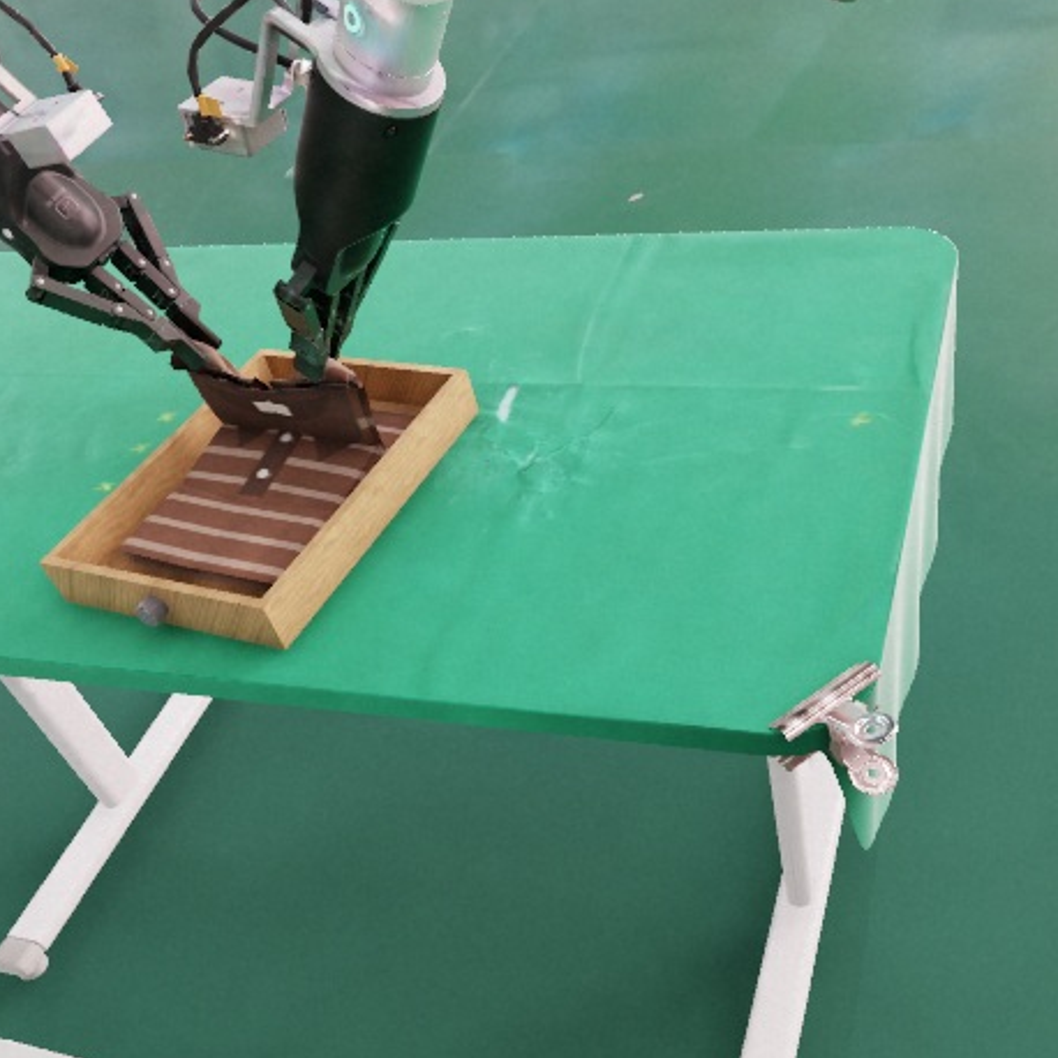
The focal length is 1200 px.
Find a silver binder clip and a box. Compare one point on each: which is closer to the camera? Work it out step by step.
Silver binder clip: at (835, 701), depth ≈ 69.5 cm
Box: at (86, 576), depth ≈ 85.3 cm
Compare the depths: 69.5 < 85.3
Closer: silver binder clip
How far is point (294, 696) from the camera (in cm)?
79.9
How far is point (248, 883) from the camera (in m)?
1.548
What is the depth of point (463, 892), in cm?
148.1
